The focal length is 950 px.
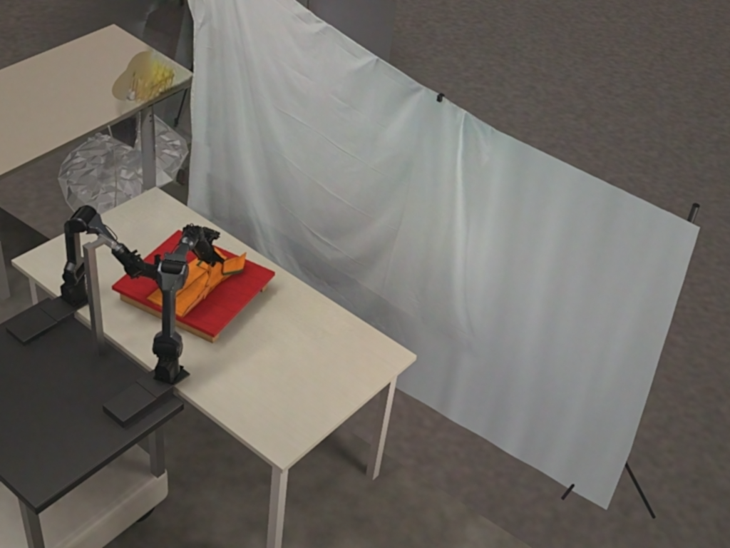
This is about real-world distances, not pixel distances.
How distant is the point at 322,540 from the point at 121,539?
0.80 m

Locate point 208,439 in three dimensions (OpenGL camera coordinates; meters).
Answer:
(-0.691, -0.729, -4.182)

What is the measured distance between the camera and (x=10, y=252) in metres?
4.97

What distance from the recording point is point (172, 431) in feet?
13.76

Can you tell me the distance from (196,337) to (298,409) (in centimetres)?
52.2

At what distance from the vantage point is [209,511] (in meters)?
3.90

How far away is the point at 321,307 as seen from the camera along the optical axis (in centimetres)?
381.7

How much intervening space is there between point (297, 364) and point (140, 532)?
974 mm

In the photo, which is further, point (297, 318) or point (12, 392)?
point (297, 318)

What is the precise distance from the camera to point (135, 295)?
363.8 centimetres

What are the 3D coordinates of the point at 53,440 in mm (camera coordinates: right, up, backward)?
(-1055, -563, -3203)

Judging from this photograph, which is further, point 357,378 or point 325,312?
point 325,312

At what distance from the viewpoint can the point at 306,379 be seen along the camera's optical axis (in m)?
3.51

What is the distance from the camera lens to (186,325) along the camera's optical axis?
361.1 centimetres

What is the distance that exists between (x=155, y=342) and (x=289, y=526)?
3.501ft

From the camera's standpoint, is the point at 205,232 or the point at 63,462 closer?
the point at 63,462

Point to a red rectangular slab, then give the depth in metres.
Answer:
(252,282), 3.767 metres

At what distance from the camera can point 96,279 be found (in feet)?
10.79
